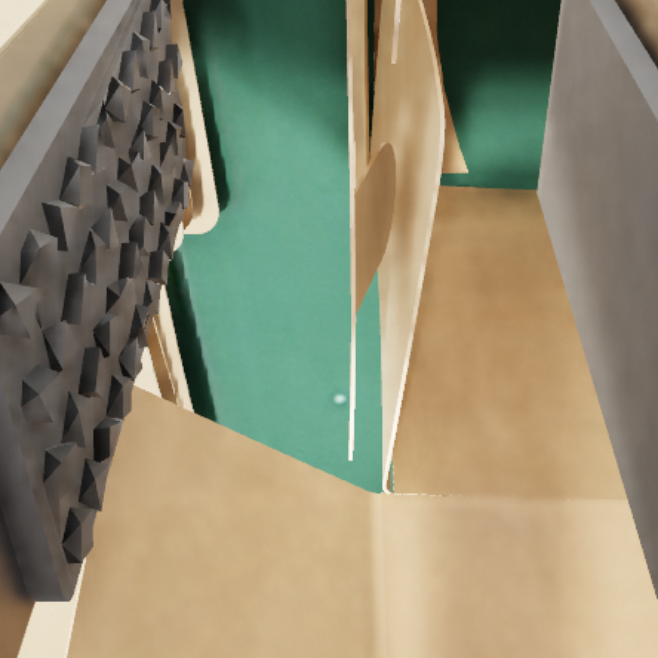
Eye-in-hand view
Input: The point at (317, 306) or the point at (228, 472), farther from camera?
Output: the point at (317, 306)
Input: What's the depth to the point at (157, 323)?
Output: 214 mm
Input: is the point at (113, 646) further away than 40 mm from cam
Output: yep
Input: what is distance of the point at (349, 602) to the camera
Output: 119 mm
Input: please estimate depth for the point at (491, 612)
Output: 122 mm
Input: How far is the point at (157, 323) from the point at (113, 646)?
Output: 124 mm
Input: Give me the range from the camera to the point at (645, 445).
Output: 60 mm
